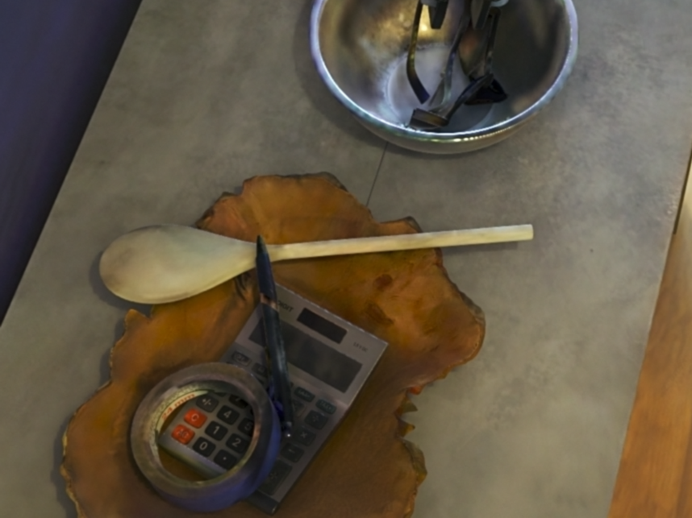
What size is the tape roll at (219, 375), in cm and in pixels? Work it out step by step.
True span: about 9.5 cm
Opposite edges: (146, 477), (268, 396)
Span in the image = sqrt((268 - 146)^2 + (477 - 396)^2) = 146 px
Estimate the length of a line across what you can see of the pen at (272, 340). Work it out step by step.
True span: about 14.3 cm
Opposite edges: (259, 235), (285, 437)
Span in the image = sqrt((285 - 259)^2 + (437 - 235)^2) = 204 px
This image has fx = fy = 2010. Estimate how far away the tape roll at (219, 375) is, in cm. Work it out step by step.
Distance from the camera = focal length * true span / span in the image = 2010 * 9.5 / 146 = 130.8 cm
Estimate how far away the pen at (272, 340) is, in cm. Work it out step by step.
Distance from the camera = focal length * true span / span in the image = 2010 * 14.3 / 204 = 140.9 cm
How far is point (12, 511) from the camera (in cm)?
134.3
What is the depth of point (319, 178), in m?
1.428
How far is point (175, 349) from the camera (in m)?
1.377
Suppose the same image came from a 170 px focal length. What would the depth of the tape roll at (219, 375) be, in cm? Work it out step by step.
Distance from the camera = focal length * true span / span in the image = 170 * 9.5 / 146 = 11.1 cm
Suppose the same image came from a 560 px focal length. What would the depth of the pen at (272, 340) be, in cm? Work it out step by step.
Distance from the camera = focal length * true span / span in the image = 560 * 14.3 / 204 = 39.3 cm
